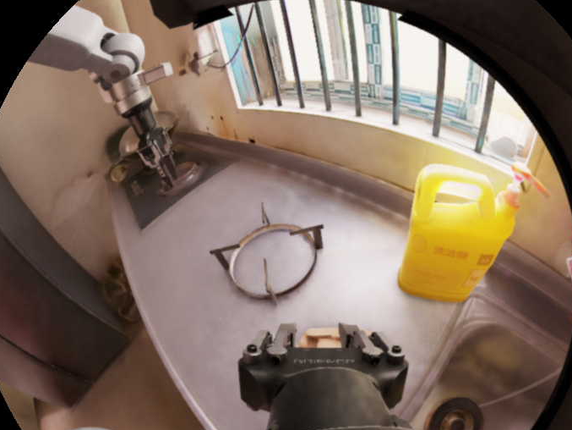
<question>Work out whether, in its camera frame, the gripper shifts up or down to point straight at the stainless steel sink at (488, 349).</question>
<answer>down</answer>
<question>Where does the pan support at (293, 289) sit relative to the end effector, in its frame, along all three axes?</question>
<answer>left: 3.6cm, up: 0.7cm, forward: 18.7cm</answer>
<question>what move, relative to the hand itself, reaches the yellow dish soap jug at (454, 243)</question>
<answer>right: 18.1cm, up: 8.3cm, forward: 3.3cm</answer>
